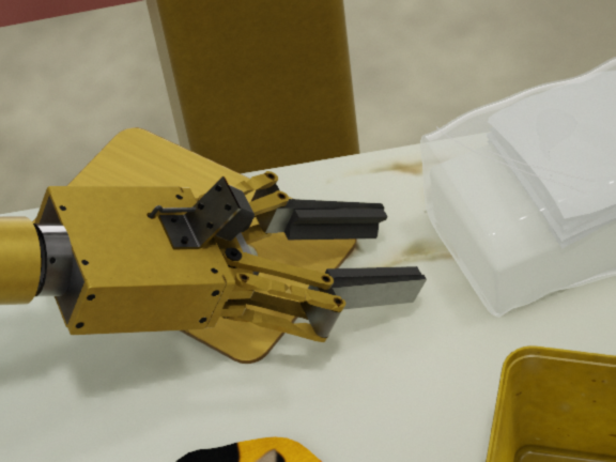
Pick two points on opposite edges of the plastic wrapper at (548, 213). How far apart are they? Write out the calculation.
Real size ≈ 12.8 cm
Endpoints: (506, 97), (575, 286)
Size in the image = √((575 - 506)² + (286 - 97)²) = 201 px
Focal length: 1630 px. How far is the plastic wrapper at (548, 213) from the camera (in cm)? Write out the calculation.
Distance = focal length × real size / size in the image = 1630 × 12.8 / 201 = 103.8 cm
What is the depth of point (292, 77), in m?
1.460
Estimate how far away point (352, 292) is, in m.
0.996
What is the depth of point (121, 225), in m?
0.948
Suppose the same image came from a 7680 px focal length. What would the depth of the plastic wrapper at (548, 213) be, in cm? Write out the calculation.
Distance = focal length × real size / size in the image = 7680 × 12.8 / 201 = 489.1 cm
